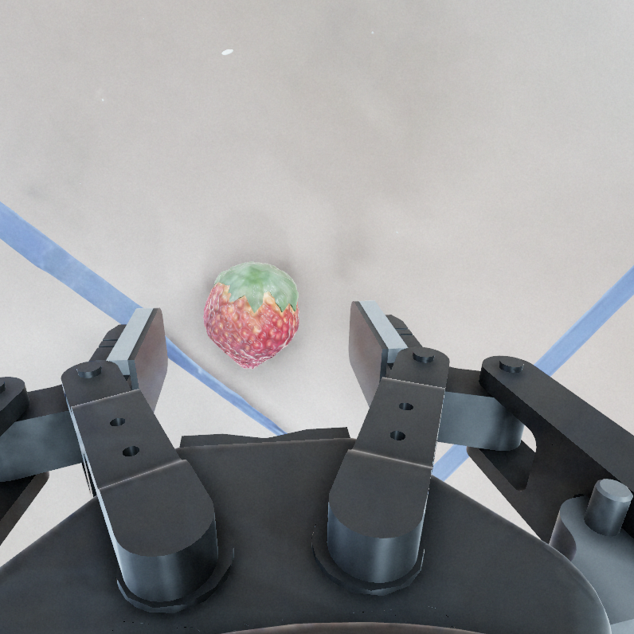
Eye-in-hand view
[request] Quick check: how far is point x=575, y=32 from point x=82, y=549 in centimeters?
[reply] Roughly 20.6cm
[request] Quick check: how far is point x=46, y=312 from point x=527, y=10 in centimeters?
[reply] Roughly 19.3cm
[request] Quick check: how far is point x=523, y=155 from point x=283, y=426 in centimeters?
[reply] Roughly 13.6cm
[request] Give me the range from the camera to point x=46, y=312. In centimeters, please.
[reply] Roughly 16.9cm
[request] Depth to point x=527, y=10, please. In centimeters, please.
[reply] Roughly 16.8cm
[request] What's the camera's distance to point x=283, y=426 in centimeters?
[reply] Roughly 19.7cm
[request] Need the farther of point x=82, y=549 and point x=269, y=119 from the camera.
[reply] Point x=269, y=119
